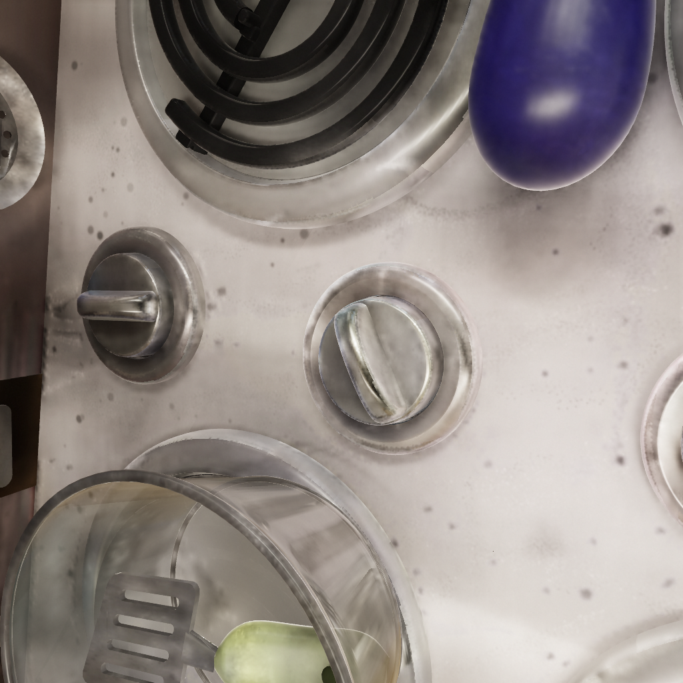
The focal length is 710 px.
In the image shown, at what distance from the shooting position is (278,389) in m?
0.221

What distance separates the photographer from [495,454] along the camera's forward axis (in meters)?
0.188

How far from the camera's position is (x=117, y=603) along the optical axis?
19.0cm

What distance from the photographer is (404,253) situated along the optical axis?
0.196 meters

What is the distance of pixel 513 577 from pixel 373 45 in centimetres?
14.2

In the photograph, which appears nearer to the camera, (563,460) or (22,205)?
(563,460)

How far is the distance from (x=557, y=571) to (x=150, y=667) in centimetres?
11.2

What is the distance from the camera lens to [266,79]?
0.193 m

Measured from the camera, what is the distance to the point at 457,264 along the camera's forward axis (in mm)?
189

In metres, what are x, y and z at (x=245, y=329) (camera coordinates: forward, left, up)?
(0.225, 0.030, 0.004)

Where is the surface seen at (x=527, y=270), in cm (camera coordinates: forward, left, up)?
(18.0, -4.7, 1.8)

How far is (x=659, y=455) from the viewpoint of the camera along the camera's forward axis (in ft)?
0.534

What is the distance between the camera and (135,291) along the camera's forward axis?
22.9 centimetres

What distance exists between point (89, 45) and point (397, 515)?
19.0cm

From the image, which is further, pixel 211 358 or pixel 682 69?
pixel 211 358

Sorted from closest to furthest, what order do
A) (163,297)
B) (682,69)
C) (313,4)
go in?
1. (682,69)
2. (313,4)
3. (163,297)

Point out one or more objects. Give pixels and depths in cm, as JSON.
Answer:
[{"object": "purple eggplant", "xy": [592, 74], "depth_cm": 13.6}]

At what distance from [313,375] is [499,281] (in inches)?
2.35
